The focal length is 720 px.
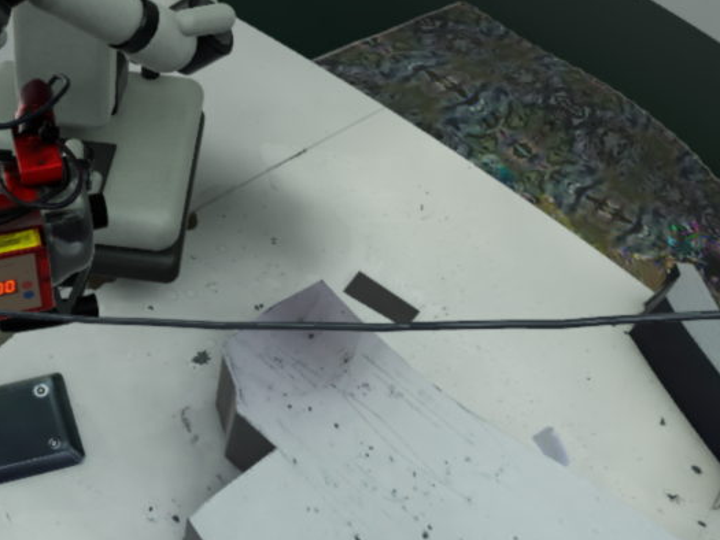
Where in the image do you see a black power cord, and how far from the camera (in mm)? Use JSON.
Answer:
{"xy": [174, 322], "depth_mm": 547}

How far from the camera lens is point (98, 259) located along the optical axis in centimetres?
117.1

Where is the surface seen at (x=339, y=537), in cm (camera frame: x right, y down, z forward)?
(-2.5, 35.1, 89.1)

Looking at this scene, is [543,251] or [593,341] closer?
[593,341]

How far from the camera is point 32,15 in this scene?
3.273ft

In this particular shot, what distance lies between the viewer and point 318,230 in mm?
1491

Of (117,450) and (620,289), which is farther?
(620,289)

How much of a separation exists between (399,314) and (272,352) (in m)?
0.371

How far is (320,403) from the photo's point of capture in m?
1.030

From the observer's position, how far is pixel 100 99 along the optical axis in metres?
1.131

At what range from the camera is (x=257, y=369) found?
3.424ft

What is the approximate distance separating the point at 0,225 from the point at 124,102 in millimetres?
742

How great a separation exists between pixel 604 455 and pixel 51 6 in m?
1.169

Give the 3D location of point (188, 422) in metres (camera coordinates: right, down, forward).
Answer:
(-0.276, 0.246, 1.111)

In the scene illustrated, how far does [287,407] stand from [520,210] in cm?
92.8

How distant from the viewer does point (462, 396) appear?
4.212 feet

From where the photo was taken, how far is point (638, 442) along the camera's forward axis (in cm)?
130.8

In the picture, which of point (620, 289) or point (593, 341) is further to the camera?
point (620, 289)
